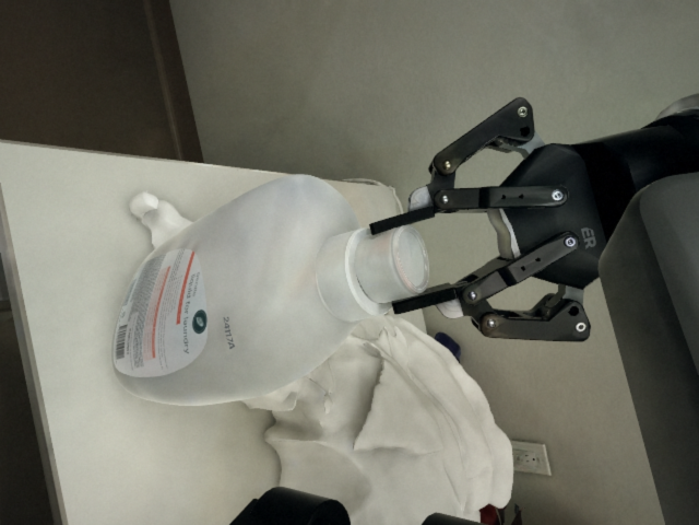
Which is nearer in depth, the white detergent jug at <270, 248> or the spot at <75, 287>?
Going with the white detergent jug at <270, 248>.
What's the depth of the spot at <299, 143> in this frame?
Close to 1.117 meters.
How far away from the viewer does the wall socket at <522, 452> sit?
Its depth is about 0.810 meters.
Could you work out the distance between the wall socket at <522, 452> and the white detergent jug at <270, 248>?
0.842 meters
